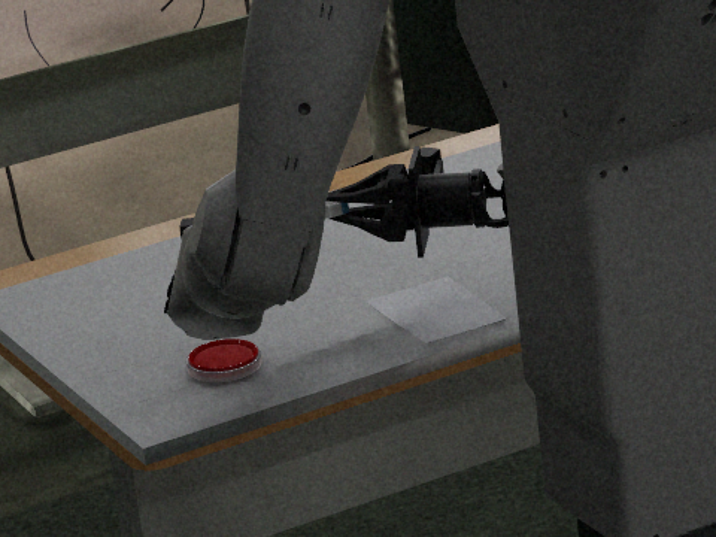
distance camera to point [318, 155] - 2.66 meters.
point [318, 155] ↔ the white paper sheet at [431, 309] distance - 0.79 meters.
straight-line distance point [551, 273] to point [533, 20] - 0.25 meters.
